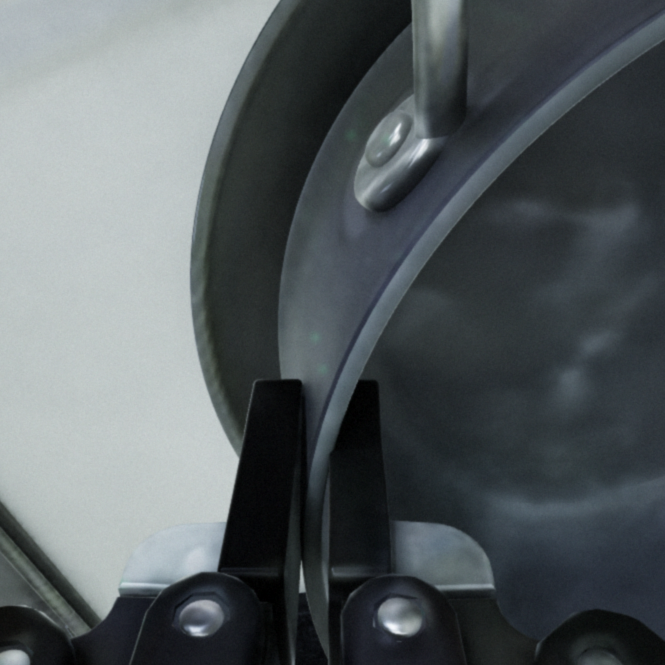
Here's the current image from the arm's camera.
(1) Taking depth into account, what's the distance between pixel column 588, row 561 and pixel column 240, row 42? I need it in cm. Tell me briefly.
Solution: About 16.9 cm.
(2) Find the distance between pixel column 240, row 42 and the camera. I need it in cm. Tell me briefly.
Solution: It's about 21.9 cm away.
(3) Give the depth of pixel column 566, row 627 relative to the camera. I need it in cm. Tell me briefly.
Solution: Maybe 7.9 cm.
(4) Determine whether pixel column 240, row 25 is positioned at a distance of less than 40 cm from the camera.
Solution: yes
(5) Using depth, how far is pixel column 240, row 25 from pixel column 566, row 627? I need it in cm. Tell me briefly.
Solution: roughly 18.4 cm
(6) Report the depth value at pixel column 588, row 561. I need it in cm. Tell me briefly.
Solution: Maybe 21.5 cm.
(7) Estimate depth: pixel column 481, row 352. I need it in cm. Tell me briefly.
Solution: 20.0 cm or so.
